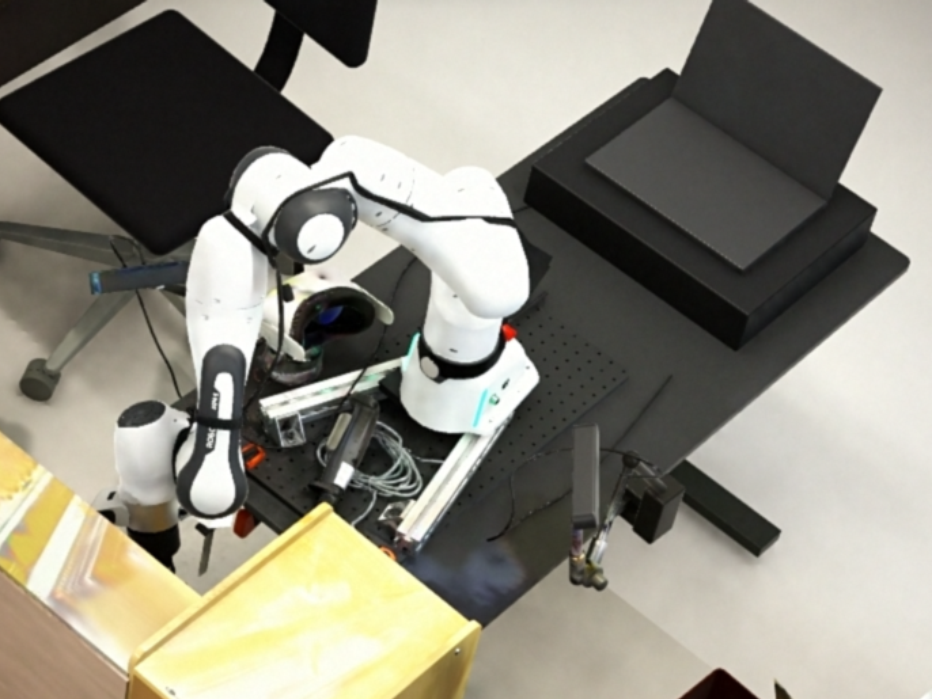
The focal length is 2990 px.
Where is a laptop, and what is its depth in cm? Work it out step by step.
Pixel: (796, 106)
Endpoints: (673, 229), (805, 39)
Size in the image = sqrt((805 - 673)^2 + (229 - 39)^2) = 231 px
True size ≈ 37.7 cm
Distance from the camera = focal length * true size / size in the image = 2990 * 37.7 / 231 = 488.0 cm
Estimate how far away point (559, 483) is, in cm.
453.3
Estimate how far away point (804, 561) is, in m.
5.47
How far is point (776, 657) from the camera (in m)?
5.32
